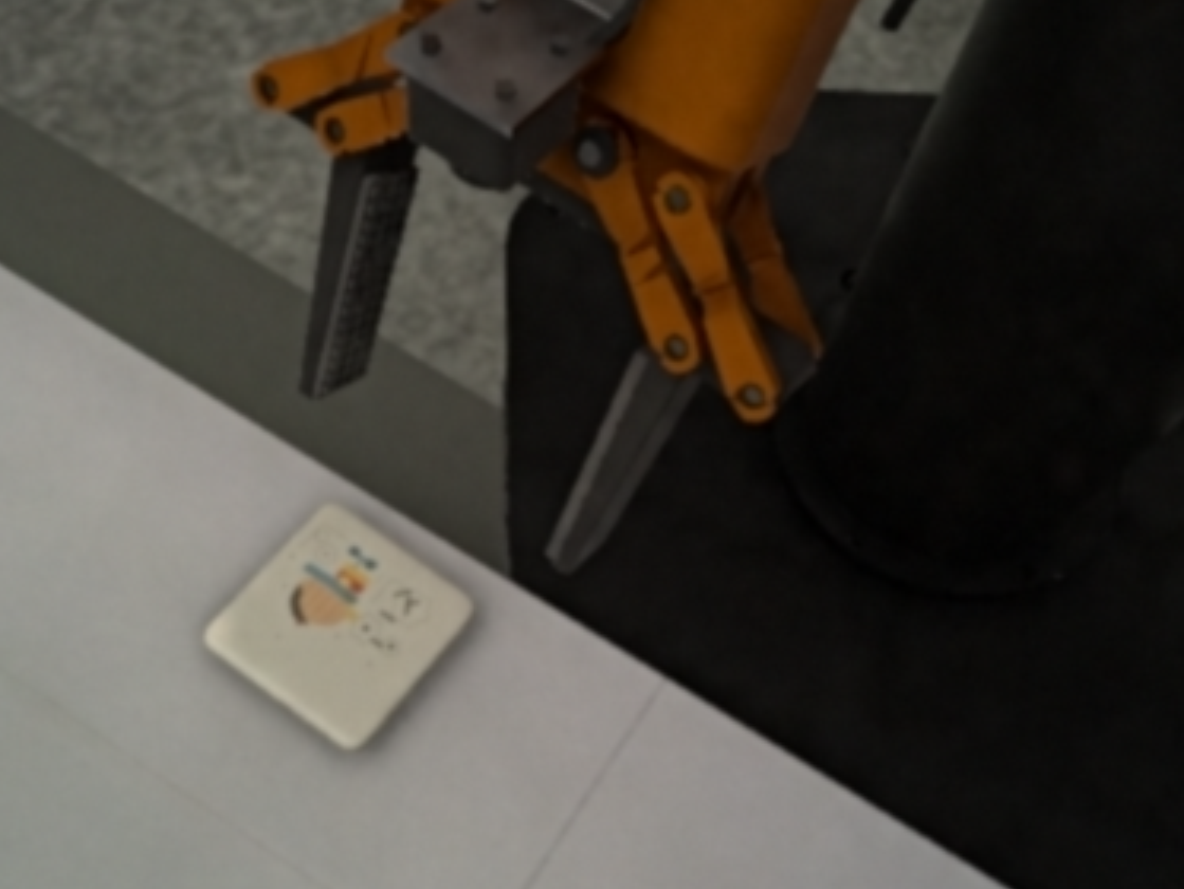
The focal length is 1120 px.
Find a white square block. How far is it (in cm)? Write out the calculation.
Location: (293, 636)
Edge pixels: (279, 703), (399, 546)
Size in pixels = sqrt((399 - 279)**2 + (703 - 546)**2) = 198 px
Real size ~ 5.7 cm
Distance = focal length * real size / size in pixels = 1120 * 5.7 / 198 = 32.2 cm
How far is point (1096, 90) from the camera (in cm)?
33.0
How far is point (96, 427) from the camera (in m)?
0.343
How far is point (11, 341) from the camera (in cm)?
35.2
